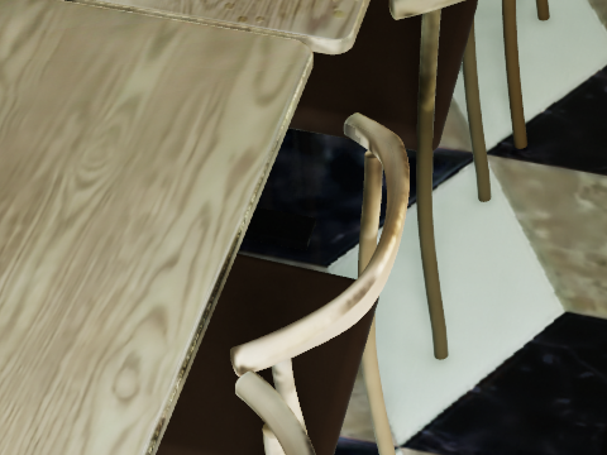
- For my depth test, please say which of the spot at pixel 368,53 and the spot at pixel 297,344 is the farther object.
- the spot at pixel 368,53
- For my depth test, please say which of the spot at pixel 286,441 and the spot at pixel 472,134 is the farther object.
- the spot at pixel 472,134
- For my depth test, please say which of the wooden chair @ 276,430 and the spot at pixel 423,239 is the farther object.
- the spot at pixel 423,239
- For my depth test, please say which of the spot at pixel 301,234 and the spot at pixel 429,129 is the farther object.
- the spot at pixel 301,234
- Straight-line distance, the spot at pixel 297,344 to the wooden chair @ 276,430? Report lengths in m.
- 0.12 m
- Estimate, in the real 3D scene, the distance from the spot at pixel 301,234 to the spot at pixel 429,129. Report lengths in m.
- 0.57 m
- distance the spot at pixel 472,134 and the spot at pixel 423,239
Report lengths in m.
- 0.40 m
